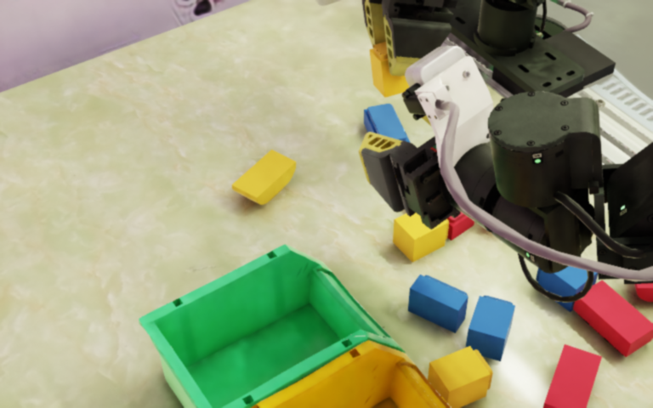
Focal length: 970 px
Which has more distance from the camera: the yellow toy brick at <281, 172> or the blue toy brick at <487, 314>? -> The yellow toy brick.
What's the depth to the red toy brick at <570, 384>? -> About 78.6 centimetres.
Give me the range from the camera to the green container at <281, 292>. -> About 84.4 centimetres.
Which of the surface at <358, 80> or the surface at <124, 399> is the shorter distance from the camera? -> The surface at <124, 399>.
